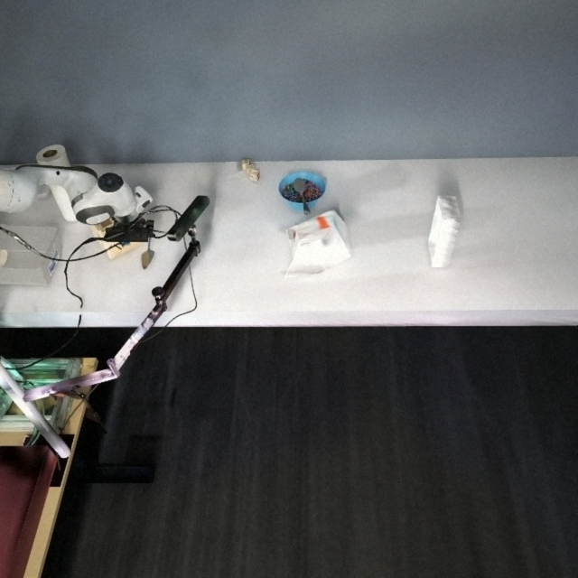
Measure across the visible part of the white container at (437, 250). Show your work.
Physical size ≈ 25.1 cm
Opposite edges: (436, 267), (451, 195)
Size in pixels = √((451 - 436)² + (267 - 195)²) = 74 px
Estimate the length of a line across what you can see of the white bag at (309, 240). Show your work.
Physical size ≈ 19.3 cm
Opposite edges: (301, 222), (324, 270)
Size in pixels = √((324 - 301)² + (270 - 222)²) = 53 px
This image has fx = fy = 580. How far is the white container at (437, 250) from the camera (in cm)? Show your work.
Distance = focal length · physical size / size in pixels = 580 · 25.1 / 74 = 196.7 cm
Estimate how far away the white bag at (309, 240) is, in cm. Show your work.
Distance = focal length · physical size / size in pixels = 580 · 19.3 / 53 = 211.2 cm
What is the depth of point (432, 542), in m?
2.41
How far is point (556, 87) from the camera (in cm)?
206.4
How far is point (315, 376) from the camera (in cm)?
292.8
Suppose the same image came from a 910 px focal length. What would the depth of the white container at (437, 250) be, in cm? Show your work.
Distance = focal length · physical size / size in pixels = 910 · 25.1 / 74 = 308.7 cm
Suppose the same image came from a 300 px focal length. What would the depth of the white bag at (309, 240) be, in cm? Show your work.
Distance = focal length · physical size / size in pixels = 300 · 19.3 / 53 = 109.2 cm
